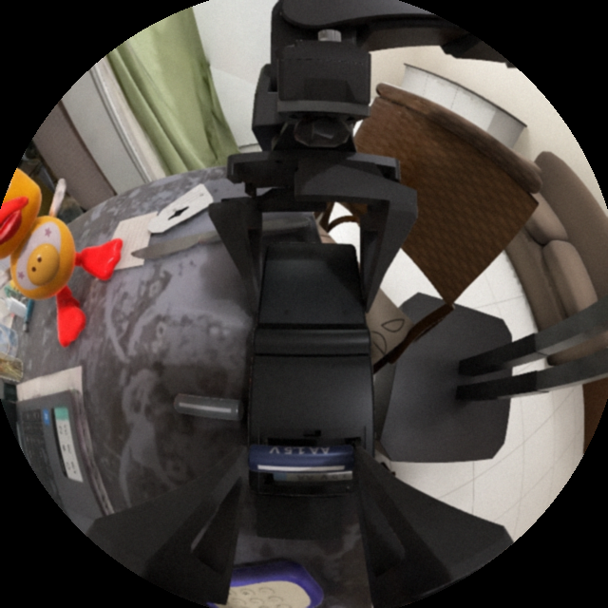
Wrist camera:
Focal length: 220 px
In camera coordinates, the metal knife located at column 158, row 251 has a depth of 187 millimetres.
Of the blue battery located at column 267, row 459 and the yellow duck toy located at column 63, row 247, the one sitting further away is the yellow duck toy.
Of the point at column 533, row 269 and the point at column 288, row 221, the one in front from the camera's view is the point at column 288, row 221.
